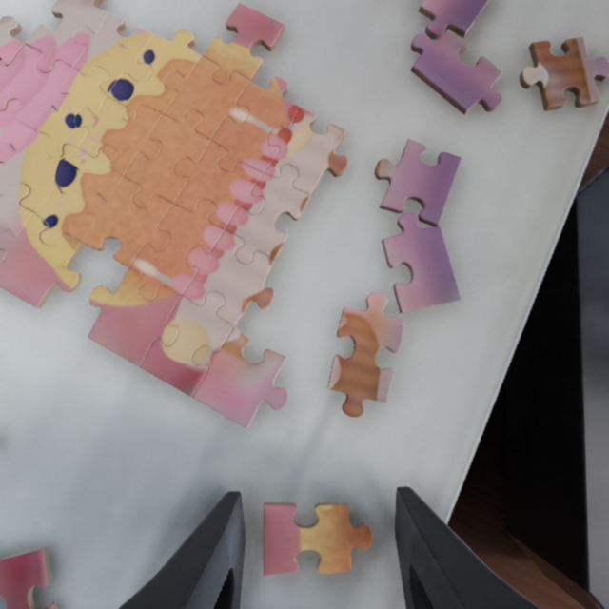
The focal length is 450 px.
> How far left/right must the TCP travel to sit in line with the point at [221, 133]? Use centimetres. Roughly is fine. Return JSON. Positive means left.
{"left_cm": 3}
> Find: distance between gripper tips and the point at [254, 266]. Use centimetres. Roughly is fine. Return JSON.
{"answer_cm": 6}
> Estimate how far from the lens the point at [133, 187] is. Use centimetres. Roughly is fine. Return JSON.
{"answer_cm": 12}
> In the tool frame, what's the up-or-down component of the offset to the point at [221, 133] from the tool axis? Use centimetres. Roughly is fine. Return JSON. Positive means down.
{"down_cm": -8}
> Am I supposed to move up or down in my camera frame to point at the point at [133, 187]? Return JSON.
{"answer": "up"}
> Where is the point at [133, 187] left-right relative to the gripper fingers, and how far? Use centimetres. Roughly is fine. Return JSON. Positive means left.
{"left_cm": 5}
